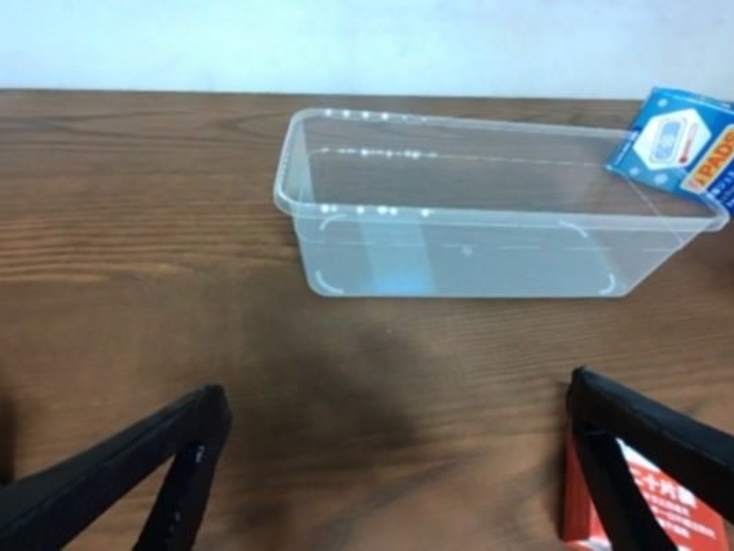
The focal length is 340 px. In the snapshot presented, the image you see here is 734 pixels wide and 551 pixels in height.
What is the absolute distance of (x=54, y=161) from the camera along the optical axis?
15.31 inches

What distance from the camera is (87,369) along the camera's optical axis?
0.241 meters

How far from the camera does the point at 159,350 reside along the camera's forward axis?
25.1 centimetres

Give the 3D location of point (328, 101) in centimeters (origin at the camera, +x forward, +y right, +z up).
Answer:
(52.7, -5.5, 26.5)

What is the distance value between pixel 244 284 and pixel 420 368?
0.520 ft

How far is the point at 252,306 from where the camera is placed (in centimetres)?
27.8

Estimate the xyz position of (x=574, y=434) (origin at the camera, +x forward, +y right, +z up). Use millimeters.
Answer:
(85, 55, -42)

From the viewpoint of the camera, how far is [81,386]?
0.768ft

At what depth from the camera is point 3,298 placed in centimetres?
27.6

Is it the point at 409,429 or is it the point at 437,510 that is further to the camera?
the point at 409,429

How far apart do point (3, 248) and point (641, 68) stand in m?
0.913

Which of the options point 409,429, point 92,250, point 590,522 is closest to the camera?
point 590,522

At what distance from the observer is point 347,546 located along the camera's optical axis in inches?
7.13

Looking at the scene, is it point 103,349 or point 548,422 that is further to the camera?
point 103,349

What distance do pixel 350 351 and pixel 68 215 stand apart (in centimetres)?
29.2

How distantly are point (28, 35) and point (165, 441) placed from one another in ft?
2.012

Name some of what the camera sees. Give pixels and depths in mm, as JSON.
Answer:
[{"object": "clear plastic container", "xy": [391, 211], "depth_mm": 204}]

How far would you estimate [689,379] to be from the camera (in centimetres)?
24.6
